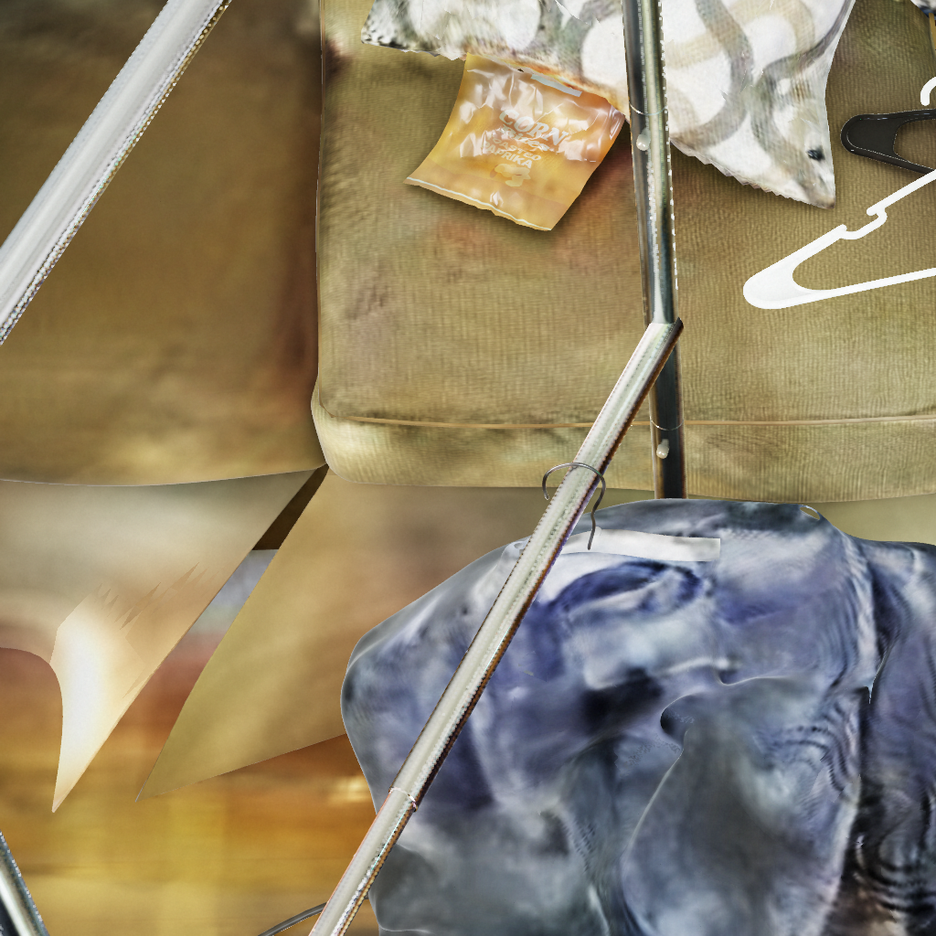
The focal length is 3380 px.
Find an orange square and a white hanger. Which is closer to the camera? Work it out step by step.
Orange square: at (508, 114), depth ~ 281.4 cm
White hanger: at (782, 288), depth ~ 249.7 cm
Depths: 249.7 < 281.4
Closer to the camera: white hanger
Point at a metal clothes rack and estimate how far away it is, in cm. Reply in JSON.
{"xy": [654, 204], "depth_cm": 214.2}
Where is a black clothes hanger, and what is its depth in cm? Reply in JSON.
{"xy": [877, 132], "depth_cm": 283.5}
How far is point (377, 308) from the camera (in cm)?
278.4
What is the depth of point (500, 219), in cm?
280.9
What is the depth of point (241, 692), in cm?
301.9
